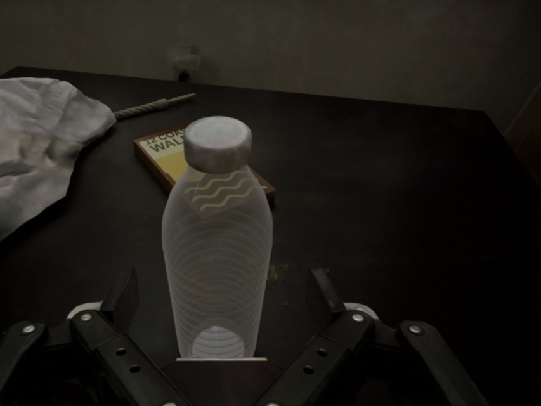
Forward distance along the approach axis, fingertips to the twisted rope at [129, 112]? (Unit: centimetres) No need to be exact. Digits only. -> 41
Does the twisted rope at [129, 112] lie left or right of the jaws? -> left
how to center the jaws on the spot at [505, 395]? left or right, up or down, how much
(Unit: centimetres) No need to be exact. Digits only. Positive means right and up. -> 21, -12
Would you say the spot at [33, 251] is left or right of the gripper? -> left
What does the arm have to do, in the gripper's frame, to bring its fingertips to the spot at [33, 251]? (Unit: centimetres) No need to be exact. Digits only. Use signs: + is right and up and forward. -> -19, -7, 16
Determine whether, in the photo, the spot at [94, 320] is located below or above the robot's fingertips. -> Below.
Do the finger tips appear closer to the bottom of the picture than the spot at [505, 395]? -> No.
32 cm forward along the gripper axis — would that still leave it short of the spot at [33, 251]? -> No.
